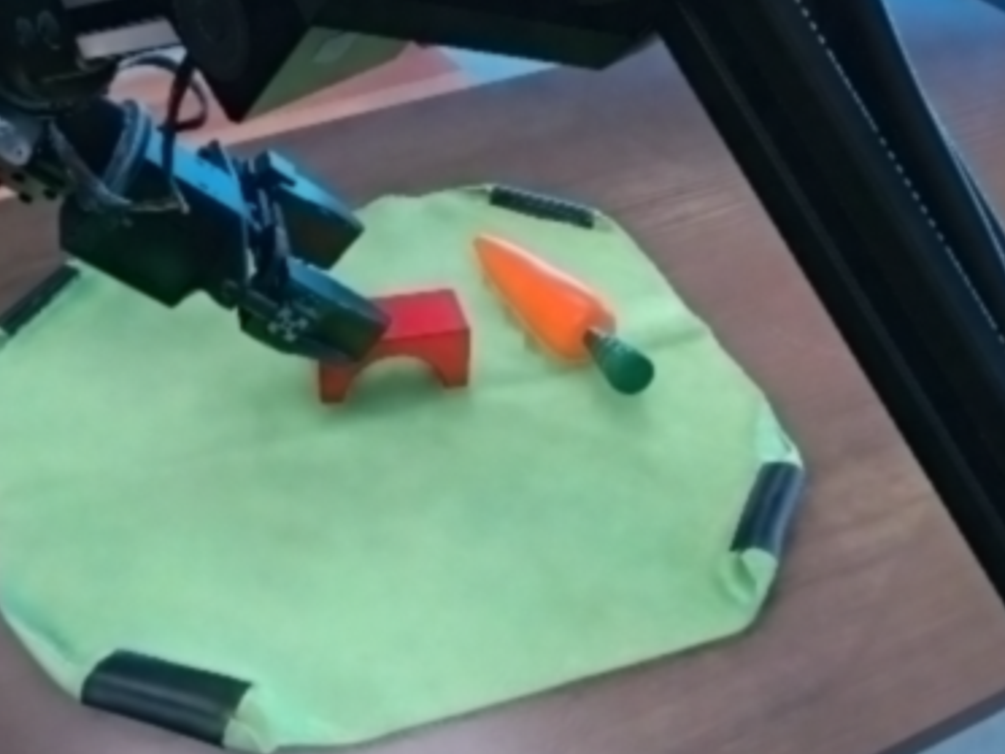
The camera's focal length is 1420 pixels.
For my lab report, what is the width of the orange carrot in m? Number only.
0.029
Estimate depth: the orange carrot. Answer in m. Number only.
0.568
